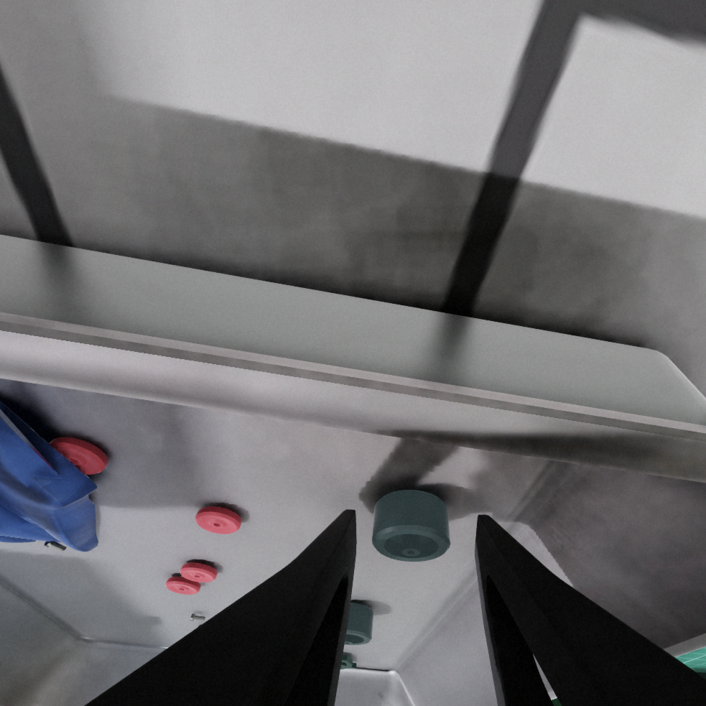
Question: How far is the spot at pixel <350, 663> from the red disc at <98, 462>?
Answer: around 0.215 metres

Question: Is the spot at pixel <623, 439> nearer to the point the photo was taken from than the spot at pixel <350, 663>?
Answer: yes

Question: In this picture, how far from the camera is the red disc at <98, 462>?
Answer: around 0.101 metres

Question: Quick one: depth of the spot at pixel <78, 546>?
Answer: around 0.135 metres

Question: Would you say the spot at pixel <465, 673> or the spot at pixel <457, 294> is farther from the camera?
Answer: the spot at pixel <465, 673>

